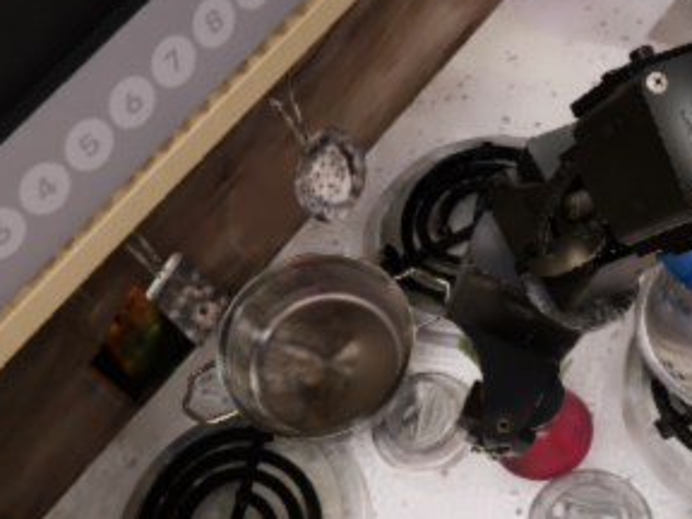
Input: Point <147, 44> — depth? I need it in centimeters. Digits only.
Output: 24.6
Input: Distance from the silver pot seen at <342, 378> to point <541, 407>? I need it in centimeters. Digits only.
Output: 15.7
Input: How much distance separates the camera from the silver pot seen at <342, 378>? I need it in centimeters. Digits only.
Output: 47.3
